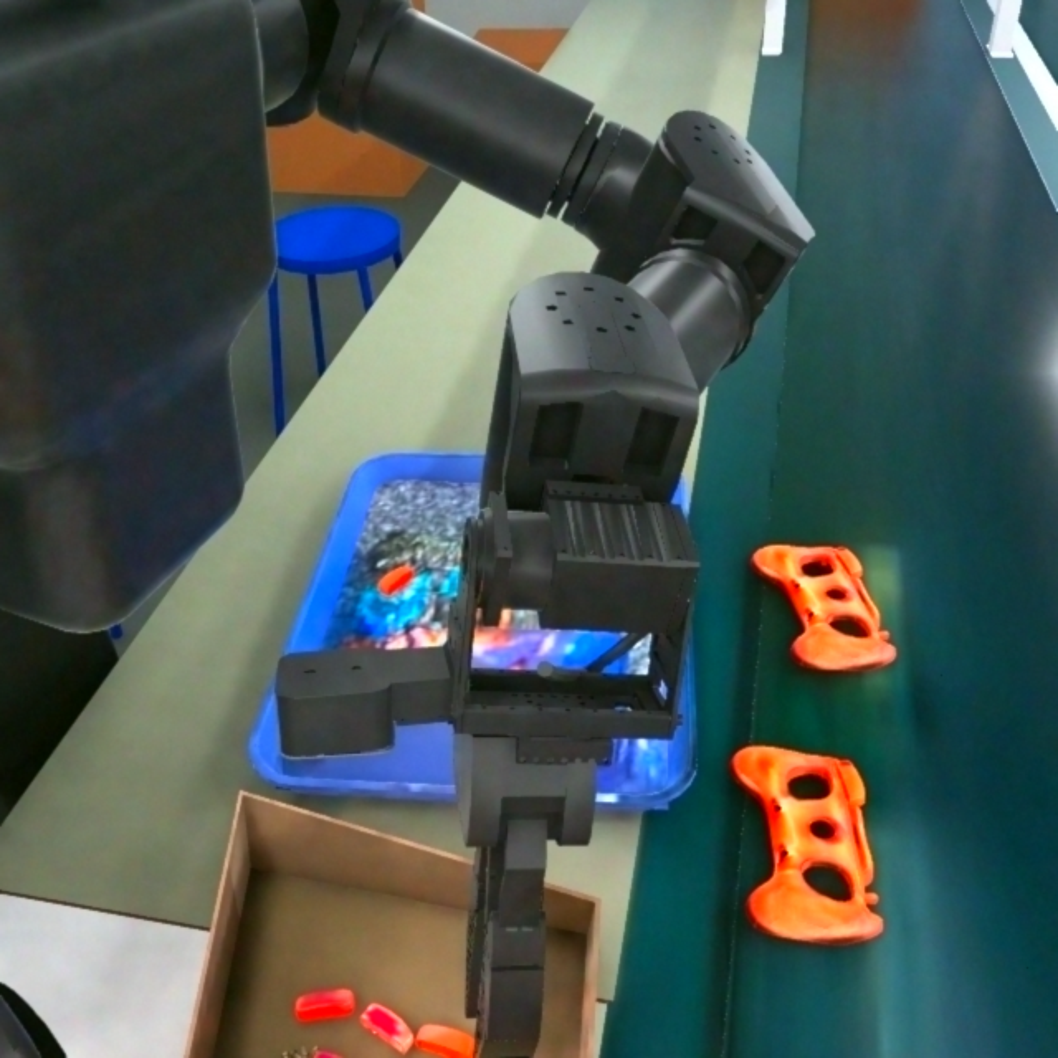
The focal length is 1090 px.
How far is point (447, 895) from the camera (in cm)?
67.2
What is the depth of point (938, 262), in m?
1.426
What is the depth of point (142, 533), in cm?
64.4
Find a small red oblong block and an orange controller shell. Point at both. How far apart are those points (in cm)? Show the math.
Small red oblong block: at (311, 1000), depth ≈ 63.0 cm
Orange controller shell: at (791, 911), depth ≈ 65.2 cm
Difference across the image ≈ 28.6 cm
Depth difference = 65.2 - 63.0 = 2.2 cm
Distance = √(difference across the image² + depth difference²) = √(28.6² + 2.2²) = 28.7 cm
